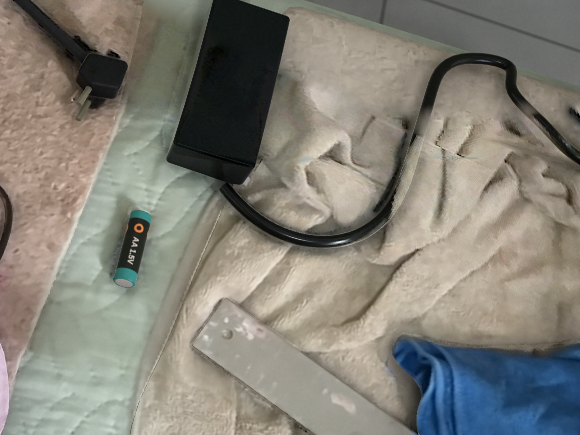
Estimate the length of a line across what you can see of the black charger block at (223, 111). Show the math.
Physical size ≈ 12.3 cm
Edges: (206, 175), (253, 5)
Size in pixels = √((253 − 206)² + (175 − 5)²) = 176 px
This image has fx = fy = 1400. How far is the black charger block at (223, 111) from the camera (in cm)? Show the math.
Depth = focal length × physical size / size in pixels = 1400 × 12.3 / 176 = 97.8 cm
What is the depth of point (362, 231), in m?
0.92
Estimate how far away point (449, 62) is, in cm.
99.4
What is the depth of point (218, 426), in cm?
84.6
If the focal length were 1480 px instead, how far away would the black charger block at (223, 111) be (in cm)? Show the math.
Depth = focal length × physical size / size in pixels = 1480 × 12.3 / 176 = 103.4 cm
